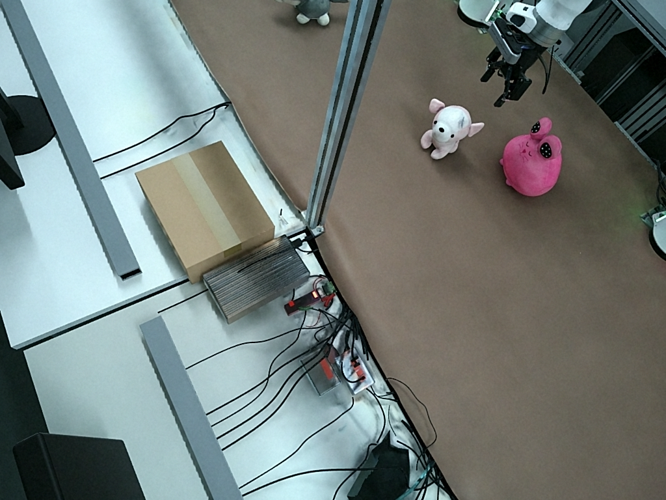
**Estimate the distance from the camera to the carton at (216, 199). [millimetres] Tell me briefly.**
The carton at (216, 199) sits about 1076 millimetres away.

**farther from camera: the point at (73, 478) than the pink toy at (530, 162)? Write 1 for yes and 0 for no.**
0

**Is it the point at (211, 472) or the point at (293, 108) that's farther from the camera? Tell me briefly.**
The point at (293, 108) is further away.

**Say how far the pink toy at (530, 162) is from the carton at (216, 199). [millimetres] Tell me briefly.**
My estimate is 882 millimetres.

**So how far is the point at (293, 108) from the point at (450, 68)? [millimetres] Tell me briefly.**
Close to 597 millimetres.

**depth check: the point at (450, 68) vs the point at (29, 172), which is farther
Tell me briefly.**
Farther: the point at (450, 68)

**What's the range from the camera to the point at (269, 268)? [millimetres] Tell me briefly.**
About 1079 millimetres.

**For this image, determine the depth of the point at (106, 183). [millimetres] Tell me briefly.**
Roughly 1167 millimetres.

